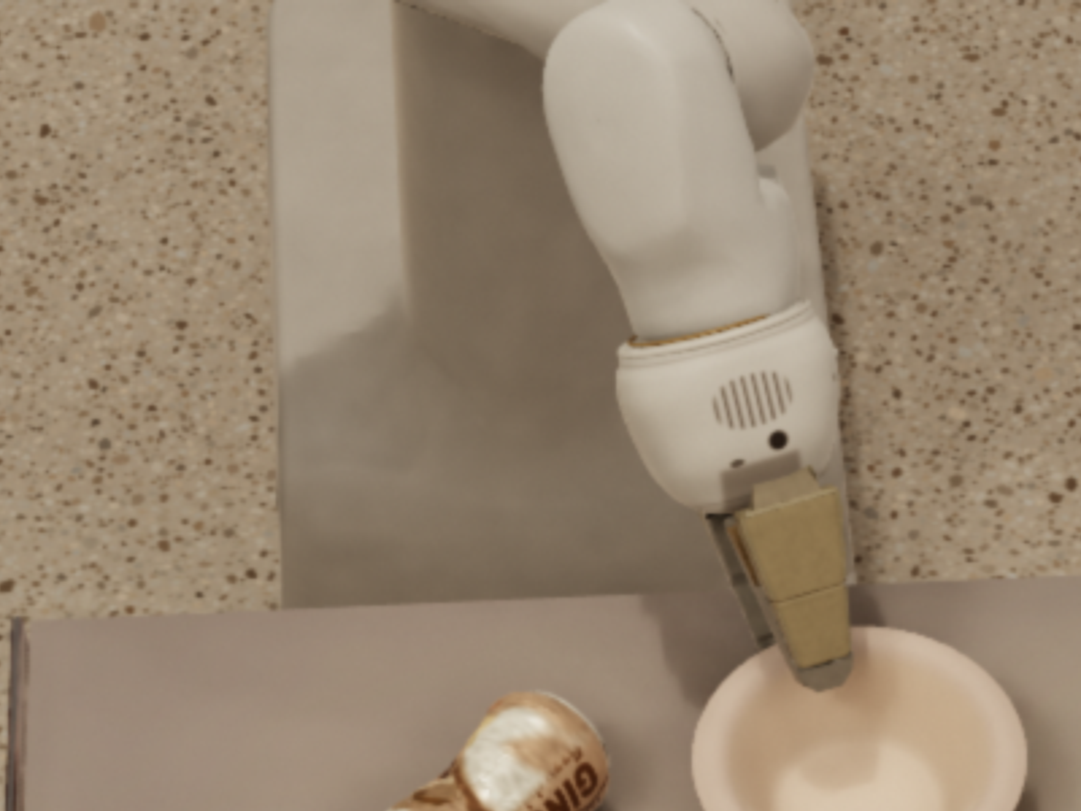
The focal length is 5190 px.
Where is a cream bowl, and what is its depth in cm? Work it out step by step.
Position in the image: (901, 766)
Opposite edges: (692, 759), (1026, 759)
Size in the image = 1026 − 692 = 334 px
Real size ≈ 14.5 cm
Distance = focal length × real size ÷ size in the image = 5190 × 14.5 ÷ 334 = 225.3 cm
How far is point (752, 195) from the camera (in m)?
2.211
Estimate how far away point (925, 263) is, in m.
3.571
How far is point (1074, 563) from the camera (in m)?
3.414
